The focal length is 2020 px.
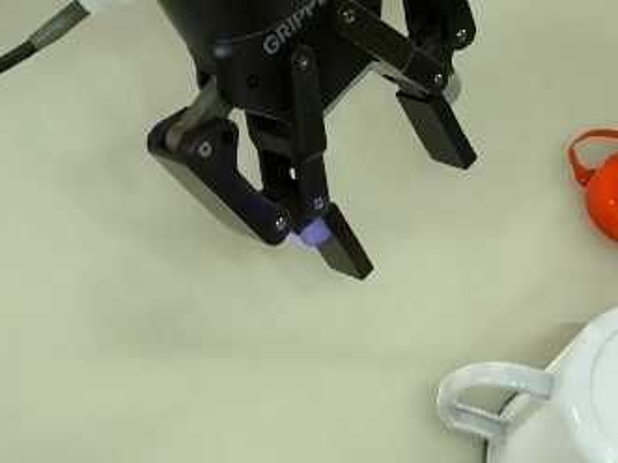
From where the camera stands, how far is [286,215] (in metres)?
0.745

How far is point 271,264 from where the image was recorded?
849 millimetres

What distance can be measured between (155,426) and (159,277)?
0.067m

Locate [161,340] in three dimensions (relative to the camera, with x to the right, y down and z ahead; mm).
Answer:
(-60, 44, 821)

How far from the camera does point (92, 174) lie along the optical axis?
0.848 metres

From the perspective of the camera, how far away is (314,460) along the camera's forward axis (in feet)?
2.666

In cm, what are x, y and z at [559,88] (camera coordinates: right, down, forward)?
(11.5, -6.6, 92.8)

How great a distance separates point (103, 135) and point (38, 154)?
0.030m

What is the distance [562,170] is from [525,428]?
0.159 metres

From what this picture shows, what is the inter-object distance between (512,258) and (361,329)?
0.081m

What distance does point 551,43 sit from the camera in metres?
0.938

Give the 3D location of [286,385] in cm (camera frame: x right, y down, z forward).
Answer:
(-0.9, 6.3, 82.5)

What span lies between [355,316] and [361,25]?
0.154 m

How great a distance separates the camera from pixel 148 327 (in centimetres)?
82.2

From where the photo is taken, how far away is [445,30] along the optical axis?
0.776 meters

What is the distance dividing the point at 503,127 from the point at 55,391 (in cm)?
24.5

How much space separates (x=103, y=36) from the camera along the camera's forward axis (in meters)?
0.881

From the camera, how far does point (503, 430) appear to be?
0.815 metres
